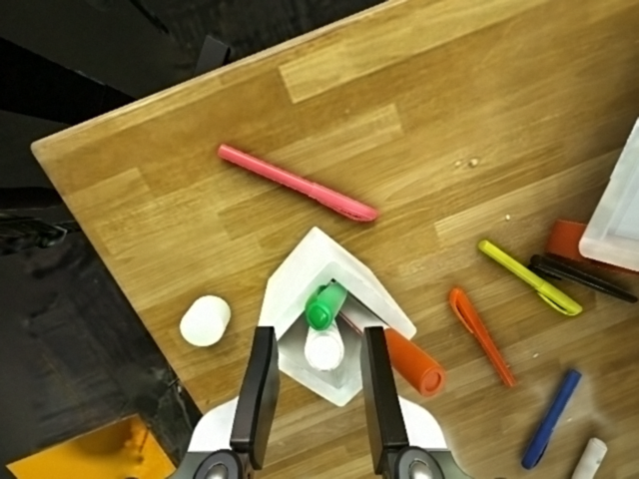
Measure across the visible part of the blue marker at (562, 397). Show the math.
Physical size ≈ 7.7 cm
Edge pixels: (546, 428), (577, 371)
Size in the image = √((577 − 546)² + (428 − 371)²) = 65 px
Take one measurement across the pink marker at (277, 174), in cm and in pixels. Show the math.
Physical size ≈ 7.5 cm
Edge pixels: (218, 149), (311, 189)
Size in the image = √((311 − 218)² + (189 − 149)²) = 101 px
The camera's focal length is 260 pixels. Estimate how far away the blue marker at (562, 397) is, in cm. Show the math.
Distance from the camera = focal length × physical size ÷ size in the image = 260 × 7.7 ÷ 65 = 30.8 cm
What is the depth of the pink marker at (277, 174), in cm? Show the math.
Distance from the camera = focal length × physical size ÷ size in the image = 260 × 7.5 ÷ 101 = 19.3 cm
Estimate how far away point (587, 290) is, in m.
0.271
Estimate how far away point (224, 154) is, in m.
0.196
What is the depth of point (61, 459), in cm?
113.0
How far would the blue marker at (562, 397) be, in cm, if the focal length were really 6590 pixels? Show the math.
Distance from the camera = focal length × physical size ÷ size in the image = 6590 × 7.7 ÷ 65 = 780.7 cm
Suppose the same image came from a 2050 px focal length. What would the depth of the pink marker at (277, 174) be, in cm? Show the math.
Distance from the camera = focal length × physical size ÷ size in the image = 2050 × 7.5 ÷ 101 = 152.2 cm
